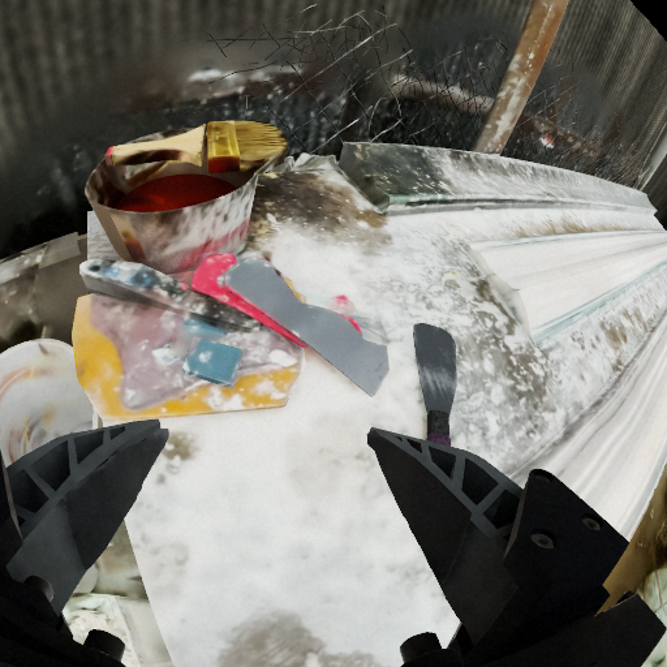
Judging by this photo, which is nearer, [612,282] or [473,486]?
[473,486]

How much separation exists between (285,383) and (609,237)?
0.85 m

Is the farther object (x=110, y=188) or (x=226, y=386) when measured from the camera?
(x=110, y=188)

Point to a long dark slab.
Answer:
(407, 177)

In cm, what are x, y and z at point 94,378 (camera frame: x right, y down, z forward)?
(-17.7, 3.2, 21.4)

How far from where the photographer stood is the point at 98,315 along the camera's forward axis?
0.800ft

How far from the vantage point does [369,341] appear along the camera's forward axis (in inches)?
11.56

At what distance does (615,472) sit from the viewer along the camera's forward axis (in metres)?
0.26

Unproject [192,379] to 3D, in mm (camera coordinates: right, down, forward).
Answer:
(-102, 33, 235)

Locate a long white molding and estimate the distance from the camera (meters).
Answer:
(575, 282), 0.434 meters

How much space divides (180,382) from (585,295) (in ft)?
1.81

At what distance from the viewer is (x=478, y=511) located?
66 mm

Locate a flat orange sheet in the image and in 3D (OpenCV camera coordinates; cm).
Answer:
(136, 344), at (-15.2, 0.7, 23.9)

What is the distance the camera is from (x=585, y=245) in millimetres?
550

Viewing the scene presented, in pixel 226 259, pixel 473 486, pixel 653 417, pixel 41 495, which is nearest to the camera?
pixel 41 495

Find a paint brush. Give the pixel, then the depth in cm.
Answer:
(254,145), 29.3 cm

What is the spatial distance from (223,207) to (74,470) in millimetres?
248

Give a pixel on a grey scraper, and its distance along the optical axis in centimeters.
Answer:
(314,326), 28.0 centimeters

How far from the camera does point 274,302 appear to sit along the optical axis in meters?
0.28

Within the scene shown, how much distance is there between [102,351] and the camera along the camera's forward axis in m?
0.23

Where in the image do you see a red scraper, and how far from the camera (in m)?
[207, 276], 0.274 m

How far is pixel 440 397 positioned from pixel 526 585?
24.4 cm

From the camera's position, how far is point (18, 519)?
39 mm
